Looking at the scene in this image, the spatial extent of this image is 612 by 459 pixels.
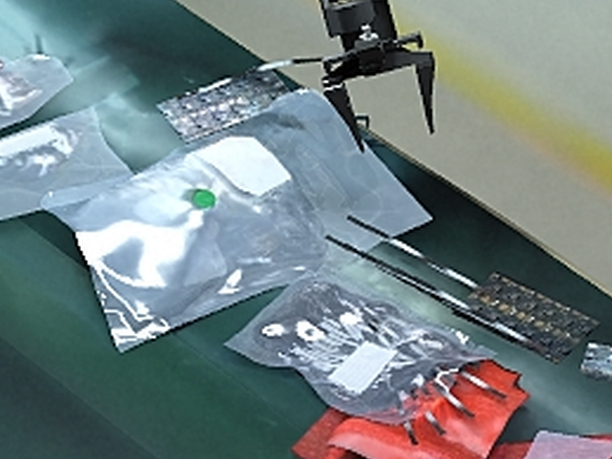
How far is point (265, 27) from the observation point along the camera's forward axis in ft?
19.90

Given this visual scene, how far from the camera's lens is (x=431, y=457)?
4.31m

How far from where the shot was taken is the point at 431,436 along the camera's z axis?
434.8 cm

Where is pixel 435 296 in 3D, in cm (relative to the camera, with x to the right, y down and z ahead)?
(13.3, 6.9, 450.7)

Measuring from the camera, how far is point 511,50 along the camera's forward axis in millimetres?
5992

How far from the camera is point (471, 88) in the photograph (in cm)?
593.9

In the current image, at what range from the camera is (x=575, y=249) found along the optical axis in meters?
5.69

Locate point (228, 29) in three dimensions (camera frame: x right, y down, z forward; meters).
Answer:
(-0.107, -0.274, 6.068)

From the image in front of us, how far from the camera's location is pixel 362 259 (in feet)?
14.93

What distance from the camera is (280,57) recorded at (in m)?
6.01

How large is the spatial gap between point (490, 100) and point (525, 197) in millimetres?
203

